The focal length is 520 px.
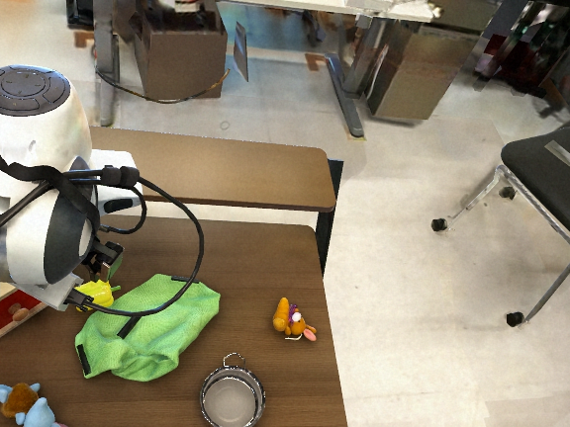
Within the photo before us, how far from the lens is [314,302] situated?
3.119ft

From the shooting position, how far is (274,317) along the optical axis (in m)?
0.890

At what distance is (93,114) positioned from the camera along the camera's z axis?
203.4 cm

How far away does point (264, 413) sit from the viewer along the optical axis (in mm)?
810

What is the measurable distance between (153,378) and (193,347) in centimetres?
8.3

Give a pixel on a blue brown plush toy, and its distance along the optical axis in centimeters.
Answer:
(29, 408), 71.3 centimeters

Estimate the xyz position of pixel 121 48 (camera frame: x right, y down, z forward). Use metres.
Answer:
(-0.727, -0.731, 2.307)

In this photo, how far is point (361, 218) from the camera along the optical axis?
2.061 meters

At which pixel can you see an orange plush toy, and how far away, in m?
(289, 320), 0.883 m

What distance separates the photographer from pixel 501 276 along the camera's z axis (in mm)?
2066

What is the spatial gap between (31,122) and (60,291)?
18.9 cm

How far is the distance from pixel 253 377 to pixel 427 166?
69.28 inches

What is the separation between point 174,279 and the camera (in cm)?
89.3

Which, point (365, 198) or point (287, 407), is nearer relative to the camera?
point (287, 407)

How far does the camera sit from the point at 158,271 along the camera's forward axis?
91.2 cm

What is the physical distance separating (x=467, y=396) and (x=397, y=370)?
25.0 centimetres

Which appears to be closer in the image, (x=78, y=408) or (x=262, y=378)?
(x=78, y=408)

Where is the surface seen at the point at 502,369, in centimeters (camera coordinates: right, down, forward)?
(75.7, 54.3, 180.4)

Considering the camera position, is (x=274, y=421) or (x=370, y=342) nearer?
(x=274, y=421)

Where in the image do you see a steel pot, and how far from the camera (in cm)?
(238,394), 81.6 cm
